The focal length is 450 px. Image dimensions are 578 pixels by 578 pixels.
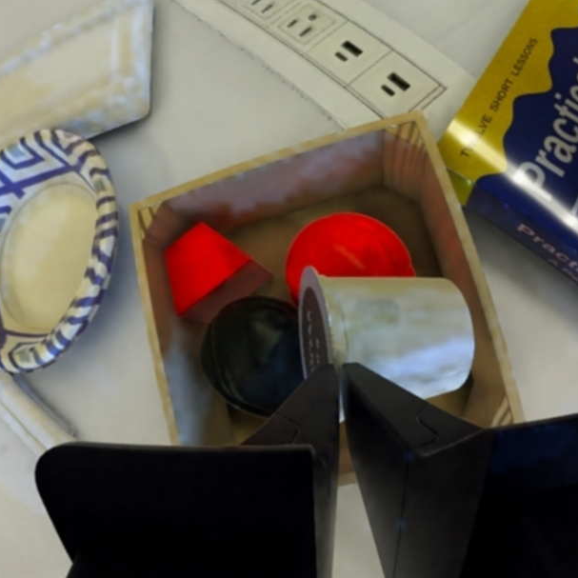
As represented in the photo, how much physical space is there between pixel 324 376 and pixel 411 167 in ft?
0.393

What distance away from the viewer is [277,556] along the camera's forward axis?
0.040 metres

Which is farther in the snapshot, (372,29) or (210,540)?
(372,29)

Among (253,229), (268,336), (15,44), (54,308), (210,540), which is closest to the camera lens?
(210,540)

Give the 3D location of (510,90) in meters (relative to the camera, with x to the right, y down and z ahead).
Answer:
(0.102, -0.092, 0.175)

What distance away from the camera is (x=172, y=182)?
0.833 ft

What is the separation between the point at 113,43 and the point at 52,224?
0.131m

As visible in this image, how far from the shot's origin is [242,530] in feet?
0.127

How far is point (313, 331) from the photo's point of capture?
5.14 inches

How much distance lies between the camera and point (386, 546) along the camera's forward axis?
0.233 feet

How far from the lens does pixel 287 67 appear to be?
248 millimetres

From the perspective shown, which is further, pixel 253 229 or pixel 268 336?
pixel 253 229

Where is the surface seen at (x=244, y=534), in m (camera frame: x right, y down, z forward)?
(-0.005, 0.024, 0.039)

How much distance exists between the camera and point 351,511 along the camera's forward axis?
0.202 meters

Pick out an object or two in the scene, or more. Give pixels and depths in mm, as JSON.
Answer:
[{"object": "patterned bowl", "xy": [54, 204], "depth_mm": 271}, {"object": "red block", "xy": [207, 260], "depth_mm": 194}]

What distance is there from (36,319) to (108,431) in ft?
0.291

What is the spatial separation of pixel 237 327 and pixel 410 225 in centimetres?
10.2

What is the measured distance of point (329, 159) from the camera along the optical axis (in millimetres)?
182
